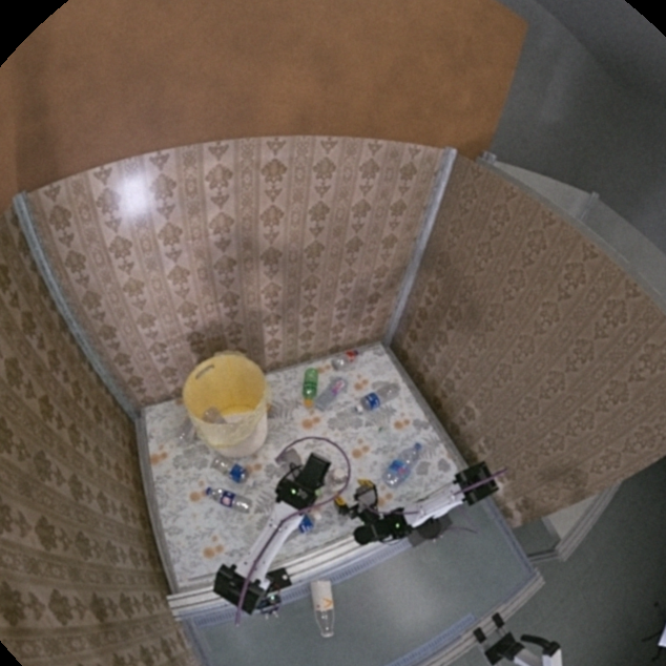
Operator: What distance separates point (206,342) from the camera? I need it in cm. Leave out the unit.
Robot: 103.4
Operator: What distance separates the clear plastic bottle at pixel (403,466) from the camera? I need it in cm. Leave out the unit.
Robot: 101.6
Operator: What distance separates point (470,344) from the camera? I need it in cm. Leave out the unit.
Robot: 100.9
Operator: What distance separates the cream bin at pixel (242,392) from the camera? I need it in cm. Leave out the unit.
Robot: 109.4
